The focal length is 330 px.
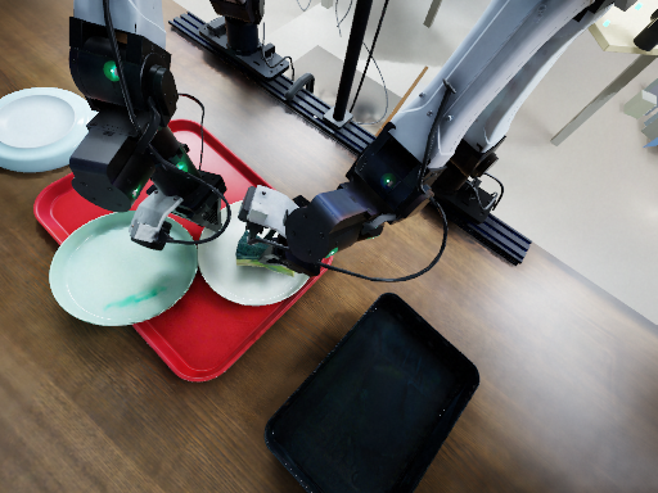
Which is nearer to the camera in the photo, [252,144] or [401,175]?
[401,175]

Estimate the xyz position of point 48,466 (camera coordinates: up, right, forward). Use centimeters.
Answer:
(-26.0, -33.2, 38.4)

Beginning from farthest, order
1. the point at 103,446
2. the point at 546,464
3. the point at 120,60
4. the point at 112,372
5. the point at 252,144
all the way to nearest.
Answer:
the point at 252,144
the point at 546,464
the point at 112,372
the point at 103,446
the point at 120,60

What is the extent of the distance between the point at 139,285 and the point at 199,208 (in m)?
0.153

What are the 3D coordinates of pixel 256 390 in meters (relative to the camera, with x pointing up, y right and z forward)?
(-0.201, -0.101, 0.451)

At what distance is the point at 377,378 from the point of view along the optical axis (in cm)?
47.2

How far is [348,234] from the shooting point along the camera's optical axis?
33.7 cm

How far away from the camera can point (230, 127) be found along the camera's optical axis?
64.0 centimetres

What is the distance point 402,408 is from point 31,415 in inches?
18.75

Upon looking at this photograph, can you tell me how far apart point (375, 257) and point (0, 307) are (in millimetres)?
550

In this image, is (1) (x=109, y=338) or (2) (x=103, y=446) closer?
(2) (x=103, y=446)

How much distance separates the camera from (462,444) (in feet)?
1.515

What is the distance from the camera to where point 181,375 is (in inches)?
16.84

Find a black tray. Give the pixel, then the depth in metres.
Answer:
(374, 429), 0.444 metres

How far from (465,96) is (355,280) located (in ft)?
1.090

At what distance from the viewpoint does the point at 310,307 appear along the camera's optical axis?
512 millimetres

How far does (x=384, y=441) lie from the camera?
0.439 metres

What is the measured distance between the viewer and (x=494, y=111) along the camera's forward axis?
405 mm
